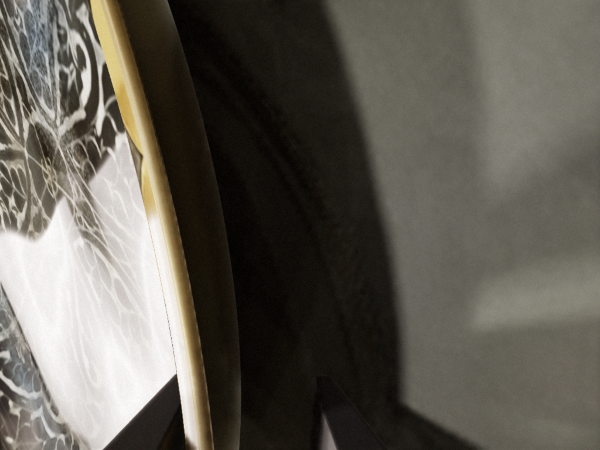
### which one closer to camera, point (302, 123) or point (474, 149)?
Point (474, 149).

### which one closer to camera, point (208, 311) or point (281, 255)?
Point (208, 311).

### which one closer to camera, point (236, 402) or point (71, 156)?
Point (236, 402).

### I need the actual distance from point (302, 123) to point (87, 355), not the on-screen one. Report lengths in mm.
Approx. 141 mm.

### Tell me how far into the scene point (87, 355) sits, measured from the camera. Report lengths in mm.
Approx. 215 mm.

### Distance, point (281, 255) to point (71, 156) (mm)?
Approx. 79 mm.

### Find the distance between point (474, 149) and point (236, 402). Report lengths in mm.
Approx. 56 mm.

